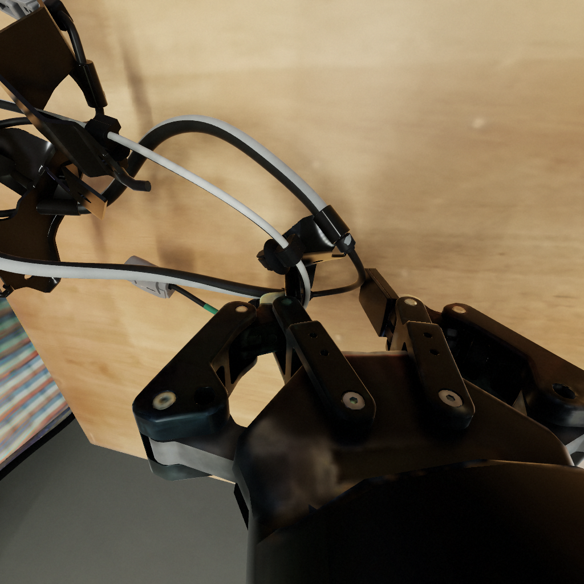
the spot at (304, 23)/the spot at (51, 197) closer to camera:
spot at (304, 23)
closest to lens, the spot at (337, 181) or the spot at (268, 458):
spot at (268, 458)
the spot at (220, 105) z-depth (inches):
7
